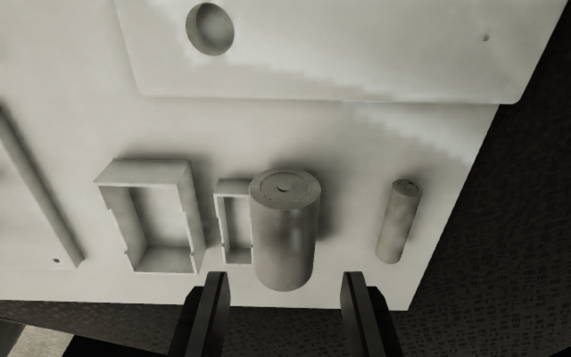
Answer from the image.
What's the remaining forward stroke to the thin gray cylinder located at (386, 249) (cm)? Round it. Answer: 4 cm
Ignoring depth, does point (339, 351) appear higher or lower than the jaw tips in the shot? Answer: lower
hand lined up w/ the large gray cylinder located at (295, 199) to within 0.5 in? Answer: no
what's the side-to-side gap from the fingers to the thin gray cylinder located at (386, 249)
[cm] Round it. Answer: right by 6 cm
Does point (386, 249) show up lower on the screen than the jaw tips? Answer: no
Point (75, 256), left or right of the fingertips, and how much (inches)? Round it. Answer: left by 5 in
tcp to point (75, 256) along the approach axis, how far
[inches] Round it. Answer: 2 in
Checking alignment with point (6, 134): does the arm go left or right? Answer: left
